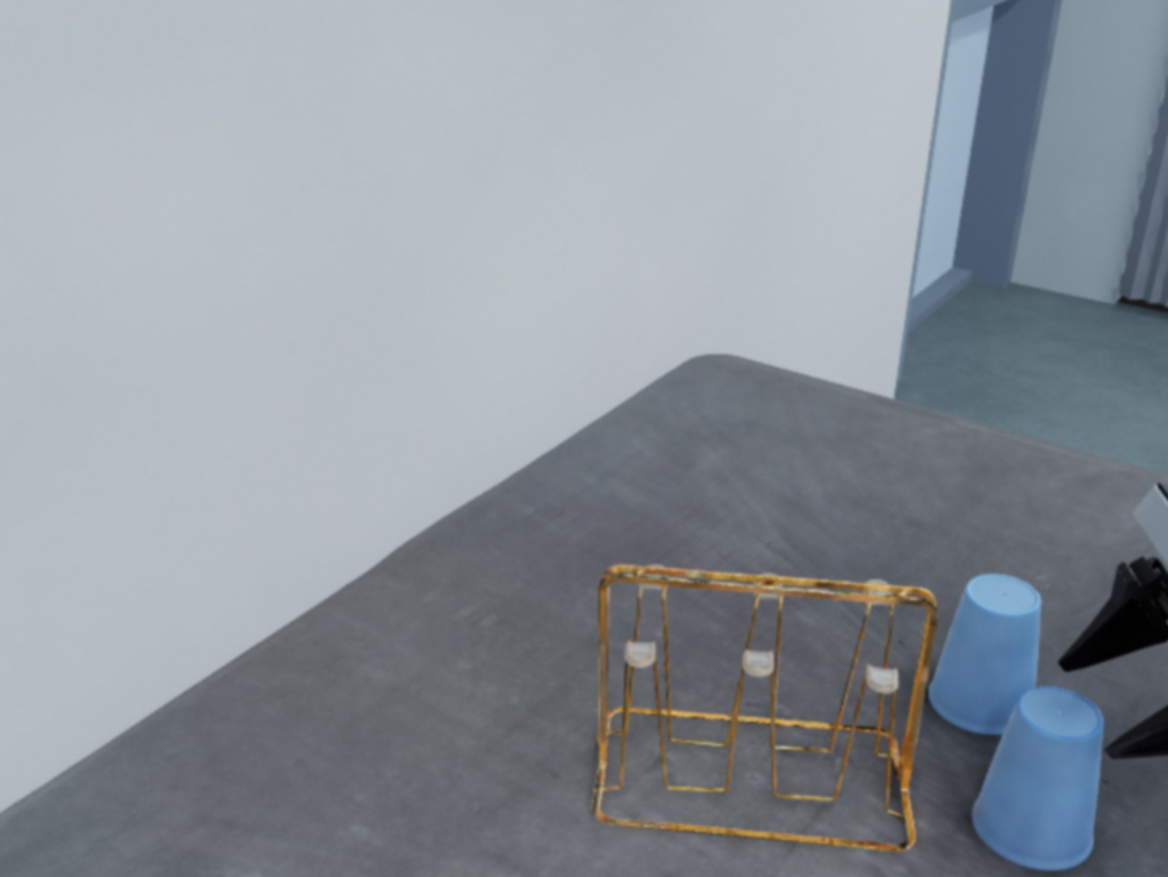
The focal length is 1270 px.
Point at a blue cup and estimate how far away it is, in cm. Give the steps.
Position in the image: (1032, 801)
Edge pixels: (1028, 868), (1046, 686)
Apparent span = √((1046 − 1028)² + (868 − 686)²) = 183 px
Actual span ≈ 12.7 cm
Depth = focal length × actual span ÷ apparent span = 1270 × 12.7 ÷ 183 = 88.1 cm
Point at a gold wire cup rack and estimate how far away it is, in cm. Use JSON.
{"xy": [633, 651], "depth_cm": 86.4}
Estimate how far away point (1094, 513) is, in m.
1.299
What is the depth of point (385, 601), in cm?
116.0
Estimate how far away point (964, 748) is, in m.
0.992
